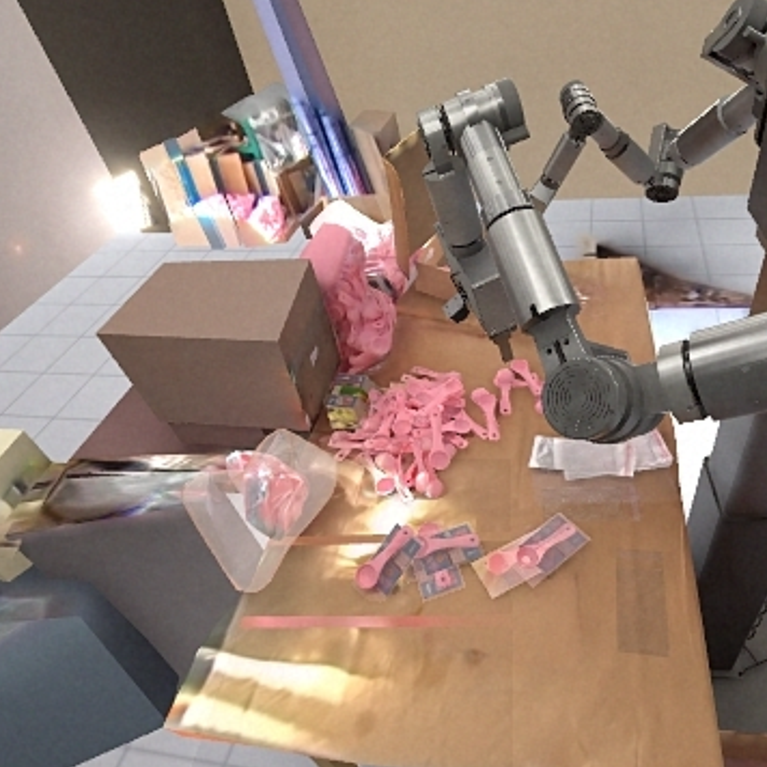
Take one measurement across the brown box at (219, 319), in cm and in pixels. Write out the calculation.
Real size: about 30.5 cm
Opposite edges: (219, 260), (219, 423)
Size in the image = 423 - 260 = 163 px
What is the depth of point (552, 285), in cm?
52.1
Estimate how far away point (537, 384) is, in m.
1.172
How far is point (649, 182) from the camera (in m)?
1.295
